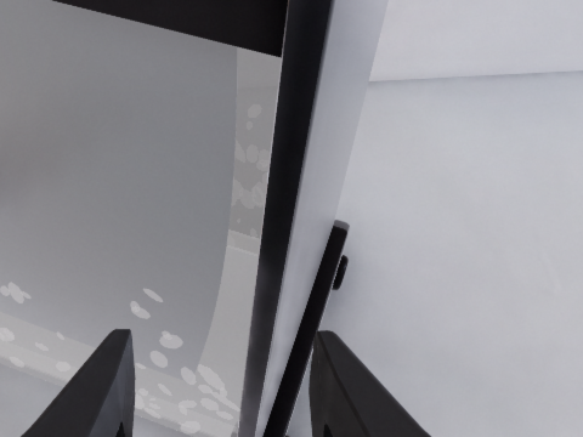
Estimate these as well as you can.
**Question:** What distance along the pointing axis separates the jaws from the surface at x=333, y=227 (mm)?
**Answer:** 111 mm along the approach axis.

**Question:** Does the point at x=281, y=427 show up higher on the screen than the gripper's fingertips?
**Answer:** No.

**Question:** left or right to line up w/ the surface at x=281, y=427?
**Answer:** Confirmed: right.

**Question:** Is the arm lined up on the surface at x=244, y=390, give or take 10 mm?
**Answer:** no

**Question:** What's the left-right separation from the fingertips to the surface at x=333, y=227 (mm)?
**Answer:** 40 mm to the right or so.

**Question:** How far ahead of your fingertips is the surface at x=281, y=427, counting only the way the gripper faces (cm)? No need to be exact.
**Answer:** About 4 cm.

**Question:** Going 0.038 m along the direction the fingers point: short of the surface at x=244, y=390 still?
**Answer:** no

